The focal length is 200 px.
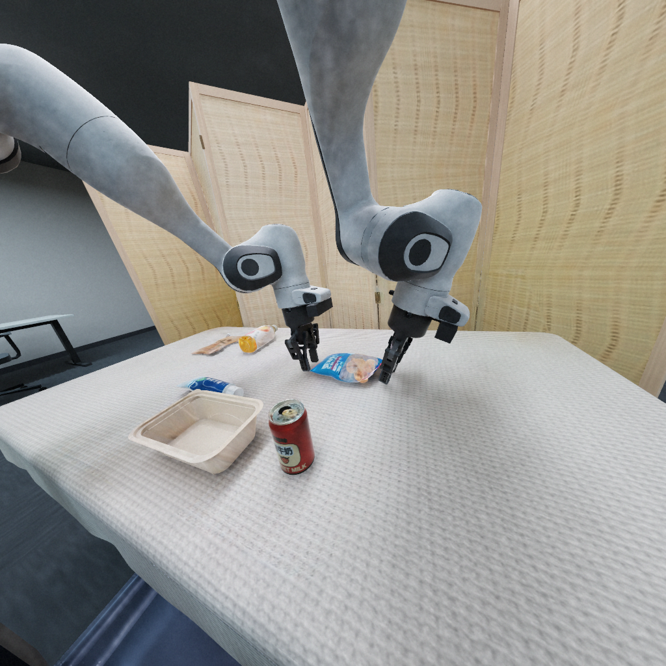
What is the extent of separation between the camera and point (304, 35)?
16.3cm

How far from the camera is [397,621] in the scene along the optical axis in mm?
159

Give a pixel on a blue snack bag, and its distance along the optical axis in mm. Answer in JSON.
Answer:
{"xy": [350, 369], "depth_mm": 467}

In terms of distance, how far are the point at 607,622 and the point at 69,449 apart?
28.63 inches

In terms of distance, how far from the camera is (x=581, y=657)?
13.7 centimetres

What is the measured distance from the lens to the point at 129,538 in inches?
9.57

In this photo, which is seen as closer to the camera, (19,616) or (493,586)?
(493,586)

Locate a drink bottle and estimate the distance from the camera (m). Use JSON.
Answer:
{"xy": [257, 339], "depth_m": 0.726}

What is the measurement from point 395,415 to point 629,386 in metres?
0.422

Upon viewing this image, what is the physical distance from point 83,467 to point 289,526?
14.90 inches

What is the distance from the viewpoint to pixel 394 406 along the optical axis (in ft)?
1.262

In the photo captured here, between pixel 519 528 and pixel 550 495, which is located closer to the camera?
pixel 519 528

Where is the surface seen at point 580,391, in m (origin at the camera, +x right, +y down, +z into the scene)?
(0.446, 0.105, 0.367)

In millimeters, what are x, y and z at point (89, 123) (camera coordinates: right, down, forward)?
(-327, -281, 274)

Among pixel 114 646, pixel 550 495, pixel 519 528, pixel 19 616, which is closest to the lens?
pixel 519 528

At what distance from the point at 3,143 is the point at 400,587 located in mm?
718

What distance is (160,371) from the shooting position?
66.4 centimetres

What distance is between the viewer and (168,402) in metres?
0.489

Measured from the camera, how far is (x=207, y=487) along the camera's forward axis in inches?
10.96

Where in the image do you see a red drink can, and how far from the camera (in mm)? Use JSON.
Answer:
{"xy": [285, 425], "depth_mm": 255}
